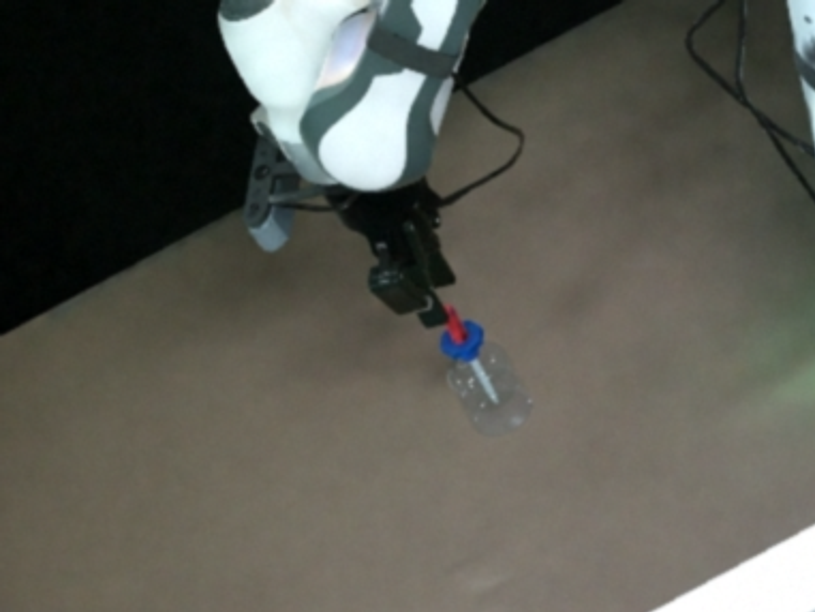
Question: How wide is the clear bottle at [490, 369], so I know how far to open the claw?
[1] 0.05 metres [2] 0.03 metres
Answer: [1] 0.05 metres

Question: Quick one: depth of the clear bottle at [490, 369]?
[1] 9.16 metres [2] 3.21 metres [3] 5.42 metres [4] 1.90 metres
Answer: [2] 3.21 metres

